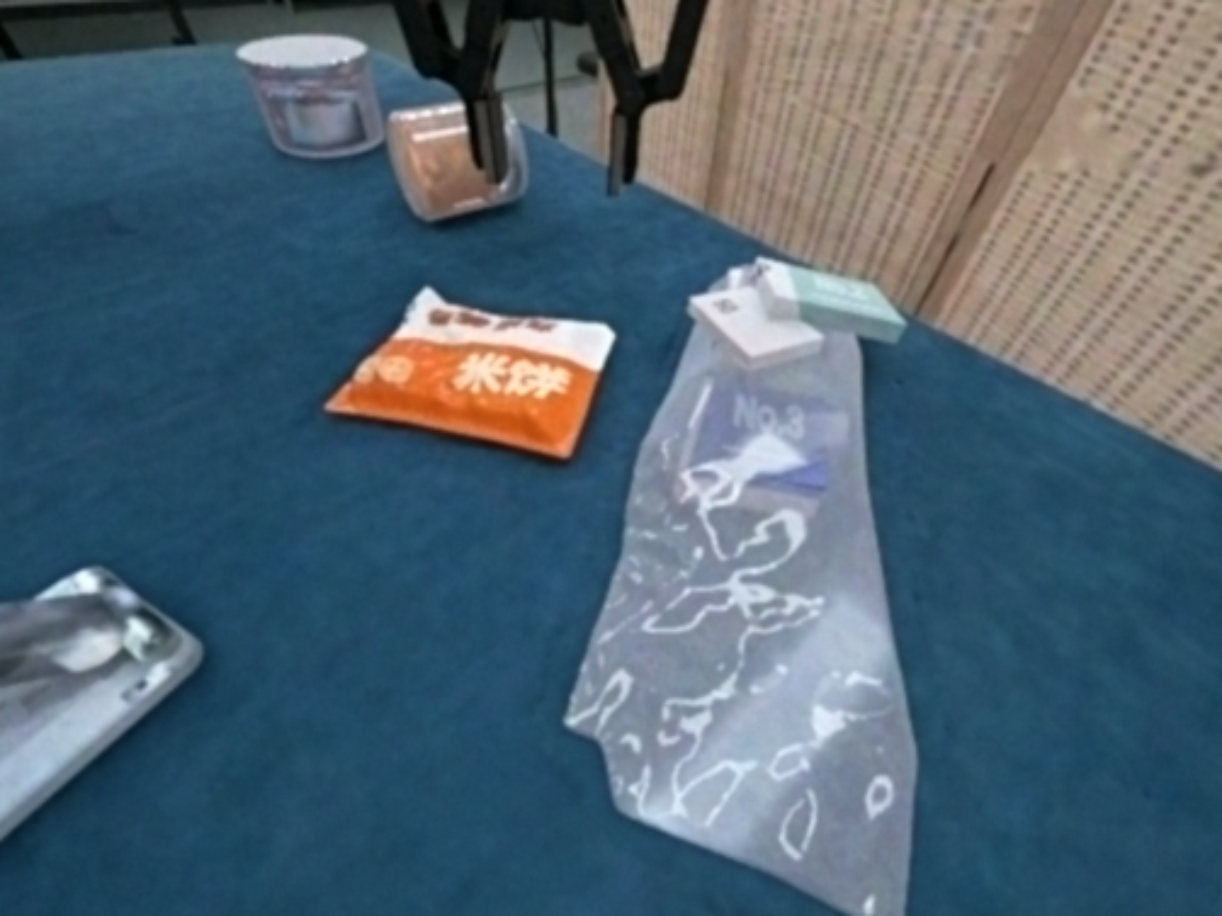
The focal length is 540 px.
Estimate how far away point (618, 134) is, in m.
0.25
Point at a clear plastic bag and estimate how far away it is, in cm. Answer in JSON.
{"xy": [751, 501], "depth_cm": 21.5}
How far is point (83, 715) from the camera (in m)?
0.16
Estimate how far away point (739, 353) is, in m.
0.26
